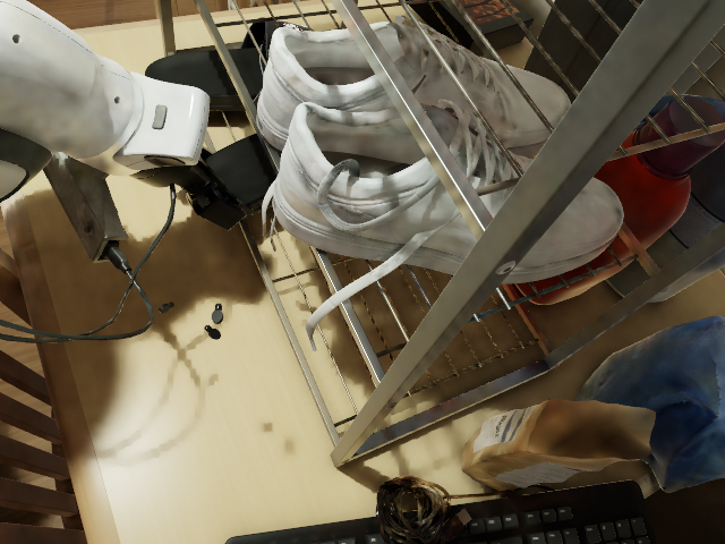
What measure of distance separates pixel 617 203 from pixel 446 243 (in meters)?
0.16

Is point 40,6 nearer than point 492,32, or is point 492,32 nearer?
point 492,32

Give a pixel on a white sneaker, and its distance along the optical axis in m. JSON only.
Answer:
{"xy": [324, 203], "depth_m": 0.375}

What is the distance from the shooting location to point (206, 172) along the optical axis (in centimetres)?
58.0

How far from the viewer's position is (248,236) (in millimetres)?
663

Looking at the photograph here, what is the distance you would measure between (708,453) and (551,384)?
174 mm

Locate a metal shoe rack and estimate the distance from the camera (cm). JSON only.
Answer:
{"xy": [531, 203], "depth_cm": 19.2}

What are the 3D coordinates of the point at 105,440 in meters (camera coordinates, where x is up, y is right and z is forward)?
(-0.166, -0.254, 0.547)

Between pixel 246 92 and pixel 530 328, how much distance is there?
16.88 inches

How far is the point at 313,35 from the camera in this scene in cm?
45.0

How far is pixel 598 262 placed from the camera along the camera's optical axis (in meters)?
0.62

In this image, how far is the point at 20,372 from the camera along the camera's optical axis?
0.64 metres

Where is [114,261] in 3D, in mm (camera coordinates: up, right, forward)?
(10, -223, 498)

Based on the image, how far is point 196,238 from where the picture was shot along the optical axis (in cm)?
67.9

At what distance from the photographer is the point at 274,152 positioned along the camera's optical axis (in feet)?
1.57

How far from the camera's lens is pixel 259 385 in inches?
23.81

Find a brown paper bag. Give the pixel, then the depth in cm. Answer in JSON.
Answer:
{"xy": [580, 435], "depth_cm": 43.3}

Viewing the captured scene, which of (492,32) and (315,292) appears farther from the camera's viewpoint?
(492,32)

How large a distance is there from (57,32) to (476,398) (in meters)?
0.52

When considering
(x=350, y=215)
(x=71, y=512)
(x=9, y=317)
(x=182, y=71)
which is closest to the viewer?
(x=350, y=215)
